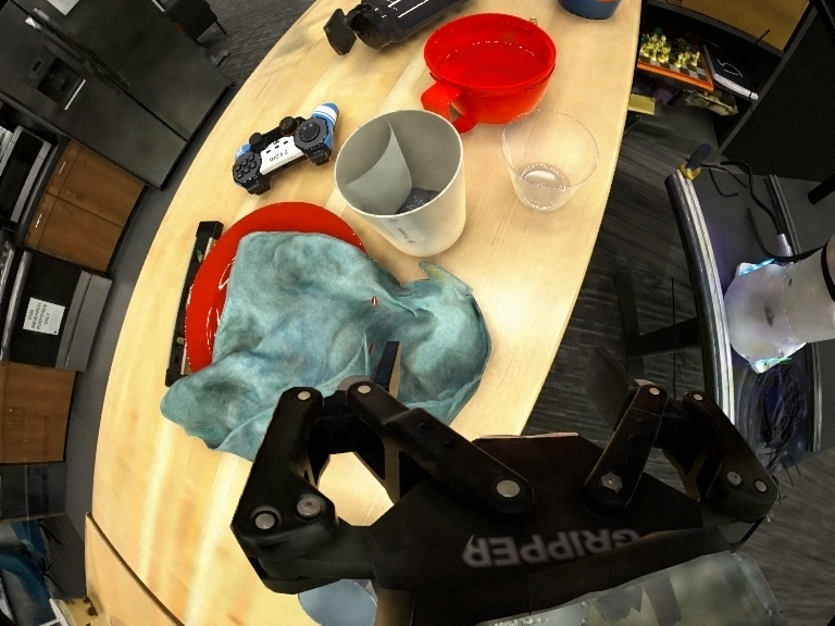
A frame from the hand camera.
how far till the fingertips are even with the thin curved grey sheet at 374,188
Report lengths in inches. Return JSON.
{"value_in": 5.1}
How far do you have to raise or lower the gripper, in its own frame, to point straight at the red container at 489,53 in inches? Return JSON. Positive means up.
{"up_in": 9.4}
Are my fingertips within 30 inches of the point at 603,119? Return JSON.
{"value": true}
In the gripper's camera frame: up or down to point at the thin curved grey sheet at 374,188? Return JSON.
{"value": "up"}
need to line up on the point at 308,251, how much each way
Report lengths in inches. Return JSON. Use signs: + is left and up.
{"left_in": 6.0, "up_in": 0.5}
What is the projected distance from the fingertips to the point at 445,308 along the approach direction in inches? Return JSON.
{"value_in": 6.4}
